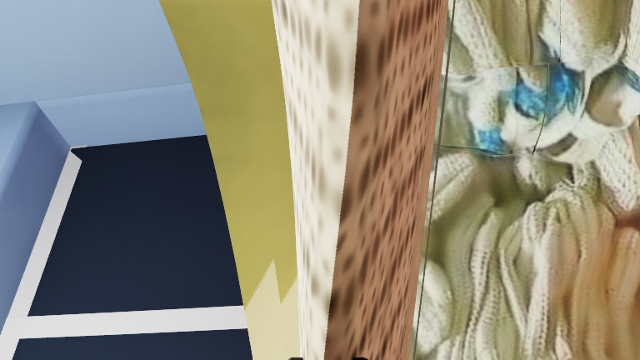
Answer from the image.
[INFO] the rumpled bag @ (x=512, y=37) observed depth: 77.8 centimeters
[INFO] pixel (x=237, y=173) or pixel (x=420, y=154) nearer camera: pixel (x=420, y=154)
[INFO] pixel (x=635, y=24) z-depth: 69.6 centimeters
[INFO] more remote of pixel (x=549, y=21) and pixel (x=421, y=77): pixel (x=549, y=21)
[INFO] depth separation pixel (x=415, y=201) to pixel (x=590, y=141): 68.1 centimeters
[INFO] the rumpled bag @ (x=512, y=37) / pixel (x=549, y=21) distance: 4.4 centimeters
